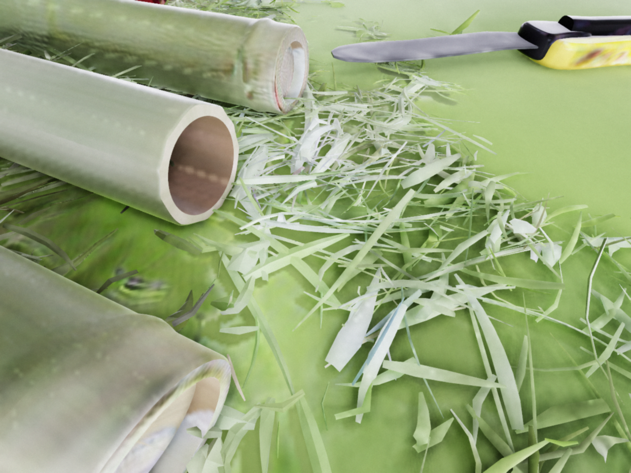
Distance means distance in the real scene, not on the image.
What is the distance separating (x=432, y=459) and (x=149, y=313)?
0.07 meters

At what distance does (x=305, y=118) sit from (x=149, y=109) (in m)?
0.06

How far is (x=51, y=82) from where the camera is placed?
0.09 metres

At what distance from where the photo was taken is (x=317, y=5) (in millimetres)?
236

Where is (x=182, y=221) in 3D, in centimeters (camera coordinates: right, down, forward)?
(-3.7, -0.4, 9.0)

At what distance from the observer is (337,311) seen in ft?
0.27

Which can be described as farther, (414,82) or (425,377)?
(414,82)

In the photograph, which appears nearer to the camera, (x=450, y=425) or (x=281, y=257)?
(x=450, y=425)

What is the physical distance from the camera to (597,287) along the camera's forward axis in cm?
8.8

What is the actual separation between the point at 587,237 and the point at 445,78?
0.11 m

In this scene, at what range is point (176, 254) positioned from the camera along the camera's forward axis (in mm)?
93

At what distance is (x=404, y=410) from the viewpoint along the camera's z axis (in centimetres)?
6.8

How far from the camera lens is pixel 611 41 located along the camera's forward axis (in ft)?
0.55

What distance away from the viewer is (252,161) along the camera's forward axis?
0.385 ft

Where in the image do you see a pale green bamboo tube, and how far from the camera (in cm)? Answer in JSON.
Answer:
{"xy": [103, 128], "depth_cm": 7.9}

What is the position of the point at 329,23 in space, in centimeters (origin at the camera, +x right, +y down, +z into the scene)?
(0.9, -14.1, 21.3)

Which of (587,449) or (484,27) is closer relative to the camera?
(587,449)

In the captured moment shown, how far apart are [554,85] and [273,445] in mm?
199
